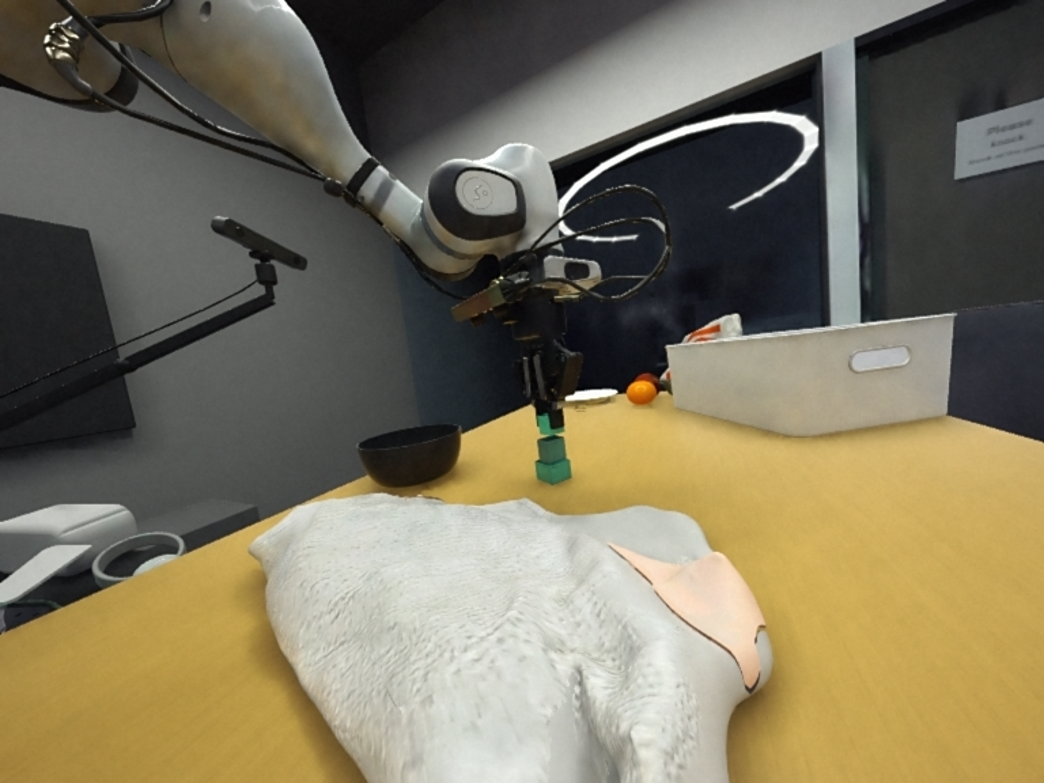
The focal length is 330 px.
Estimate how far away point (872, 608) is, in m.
0.199
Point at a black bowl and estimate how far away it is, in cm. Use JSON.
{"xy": [396, 469], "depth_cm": 48.5}
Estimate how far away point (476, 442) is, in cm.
75.4
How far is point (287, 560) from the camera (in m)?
0.238
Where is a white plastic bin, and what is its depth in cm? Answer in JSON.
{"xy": [757, 389], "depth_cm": 56.5}
